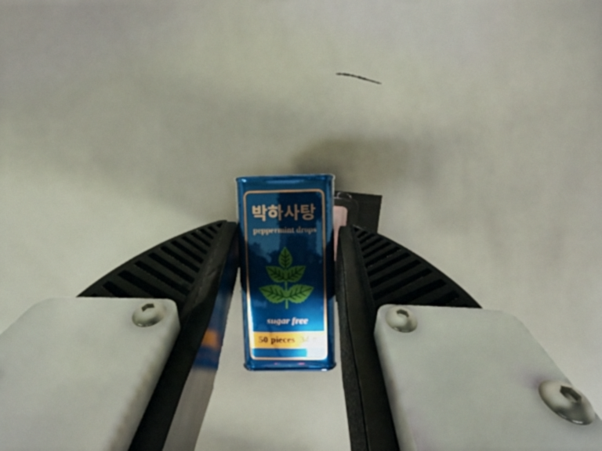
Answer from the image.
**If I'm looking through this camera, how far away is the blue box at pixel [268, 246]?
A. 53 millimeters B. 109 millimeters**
B. 109 millimeters

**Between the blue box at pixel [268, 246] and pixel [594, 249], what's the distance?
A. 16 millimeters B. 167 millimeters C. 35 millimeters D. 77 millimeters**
B. 167 millimeters

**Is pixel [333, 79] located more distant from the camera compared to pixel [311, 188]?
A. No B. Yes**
B. Yes

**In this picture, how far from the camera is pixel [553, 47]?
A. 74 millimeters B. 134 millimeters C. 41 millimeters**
B. 134 millimeters

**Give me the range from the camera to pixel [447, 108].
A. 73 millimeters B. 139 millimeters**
B. 139 millimeters

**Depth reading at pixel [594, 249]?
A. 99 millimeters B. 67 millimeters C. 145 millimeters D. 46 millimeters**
C. 145 millimeters

